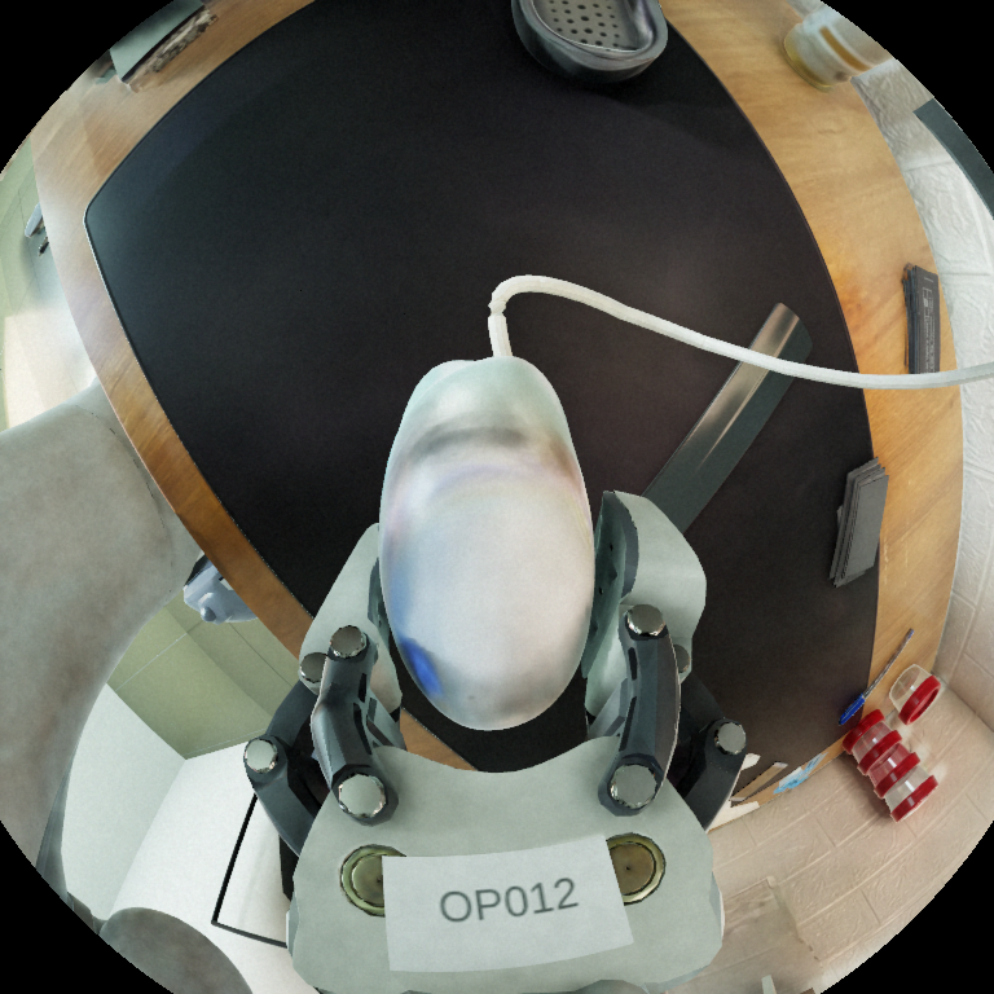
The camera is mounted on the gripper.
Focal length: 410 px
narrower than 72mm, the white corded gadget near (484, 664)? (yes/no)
Yes
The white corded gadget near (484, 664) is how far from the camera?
I'd say 79mm.
